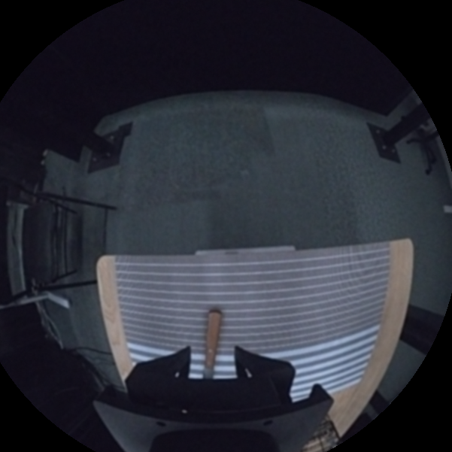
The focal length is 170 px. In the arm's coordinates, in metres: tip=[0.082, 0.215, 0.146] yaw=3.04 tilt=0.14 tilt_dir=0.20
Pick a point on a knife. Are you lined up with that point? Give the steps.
Knife: pixel (212, 326)
Spot straight below the gripper: (219, 322)
Error right in the image: about -0.008 m
Error up in the image: about -0.007 m
Image right, in the arm's axes = (cos(yaw), sin(yaw)) = (cos(3.04), sin(3.04)) = (-0.995, 0.101)
Image up, in the arm's axes = (-sin(yaw), cos(yaw)) = (-0.101, -0.995)
Move = error right * image right + error up * image up = -0.008 * (-0.995, 0.101) + (-0.007) * (-0.101, -0.995) = (0.009, 0.006) m
Target = tip + move = (0.082, 0.215) + (0.009, 0.006) = (0.091, 0.221) m
Length of the move = sqrt(0.009^2 + 0.006^2) = 0.011 m
Lined up (within 0.02 m)? 0.011 < 0.02, so yes
